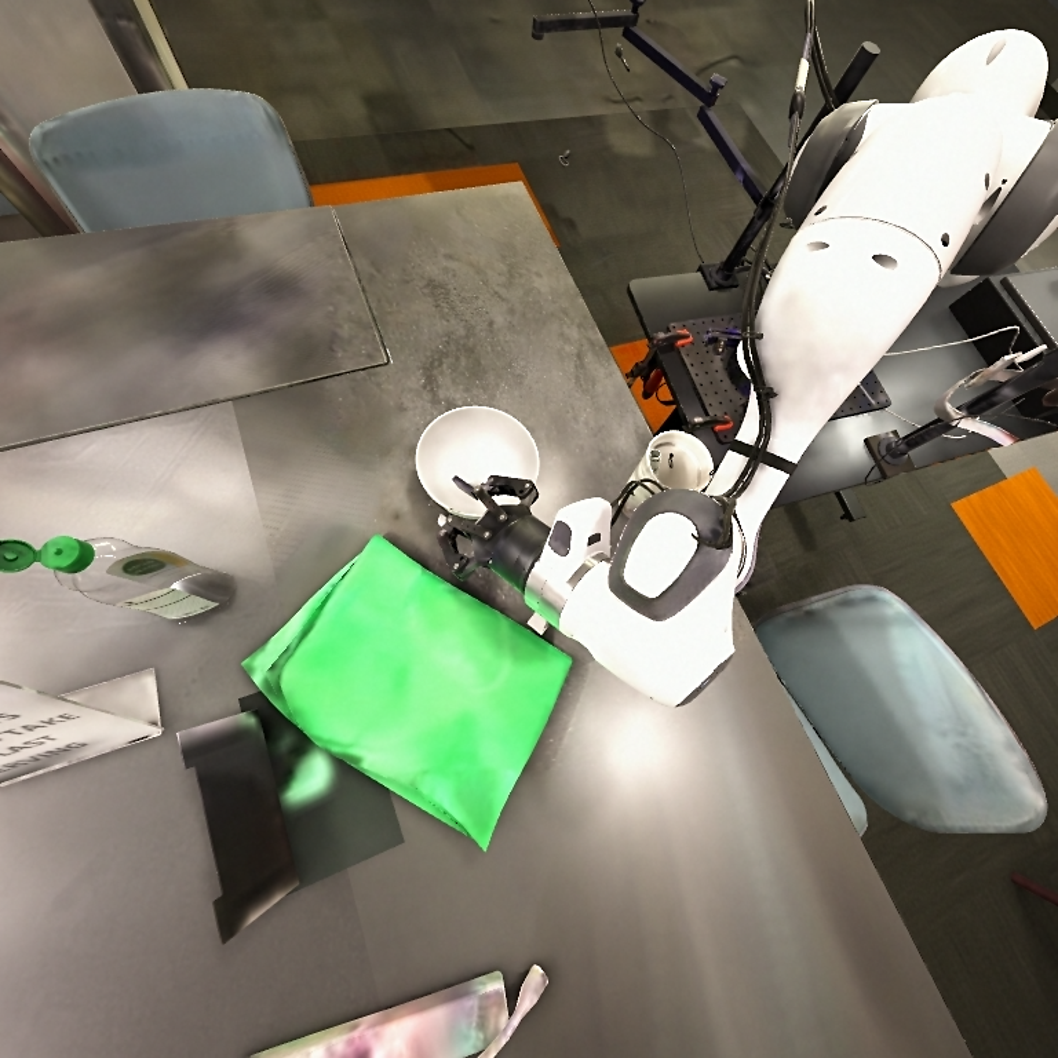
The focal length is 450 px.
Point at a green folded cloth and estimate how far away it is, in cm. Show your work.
Position in the image: (469, 681)
Edges: (300, 609), (529, 756)
Span in the image = sqrt((529 - 300)^2 + (756 - 609)^2) = 272 px
True span ≈ 34.4 cm
Distance = focal length * true span / span in the image = 450 * 34.4 / 272 = 56.9 cm
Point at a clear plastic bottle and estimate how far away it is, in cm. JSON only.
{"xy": [108, 568], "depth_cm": 40.0}
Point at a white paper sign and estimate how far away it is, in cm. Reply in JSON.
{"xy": [91, 723], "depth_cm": 45.5}
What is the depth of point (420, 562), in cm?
63.5
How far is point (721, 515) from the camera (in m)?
0.352
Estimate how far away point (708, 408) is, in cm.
93.1
